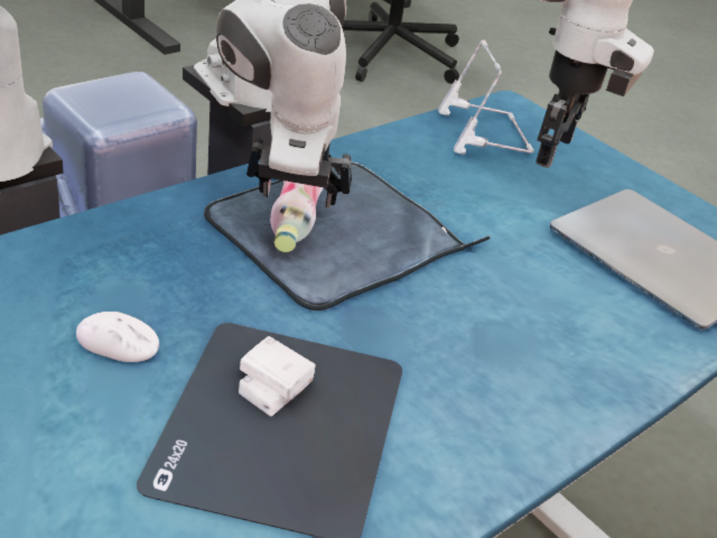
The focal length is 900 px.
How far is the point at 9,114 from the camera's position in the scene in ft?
4.22

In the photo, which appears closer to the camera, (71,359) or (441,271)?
(71,359)

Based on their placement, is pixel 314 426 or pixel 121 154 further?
pixel 121 154

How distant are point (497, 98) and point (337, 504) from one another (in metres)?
1.08

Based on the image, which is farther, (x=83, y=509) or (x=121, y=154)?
(x=121, y=154)

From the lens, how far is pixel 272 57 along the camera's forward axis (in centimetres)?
107.4

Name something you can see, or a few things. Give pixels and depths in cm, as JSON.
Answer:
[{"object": "white rectangular box", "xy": [290, 379], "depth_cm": 103.9}, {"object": "laptop", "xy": [676, 276], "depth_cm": 135.5}]

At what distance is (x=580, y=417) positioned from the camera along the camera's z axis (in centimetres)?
110.8

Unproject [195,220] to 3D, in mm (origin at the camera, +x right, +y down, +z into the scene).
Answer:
(-241, -72, 1334)

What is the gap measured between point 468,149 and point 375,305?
1.633ft

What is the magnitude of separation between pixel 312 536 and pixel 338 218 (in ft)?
1.89

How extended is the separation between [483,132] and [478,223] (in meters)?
0.31

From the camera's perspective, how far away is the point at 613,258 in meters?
1.37

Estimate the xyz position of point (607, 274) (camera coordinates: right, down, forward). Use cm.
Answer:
(37.6, 0.8, 136.1)

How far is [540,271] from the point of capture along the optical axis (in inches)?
52.87

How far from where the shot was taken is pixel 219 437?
1004mm

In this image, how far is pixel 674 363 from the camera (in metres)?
1.21

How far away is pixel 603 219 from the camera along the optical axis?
1.46m
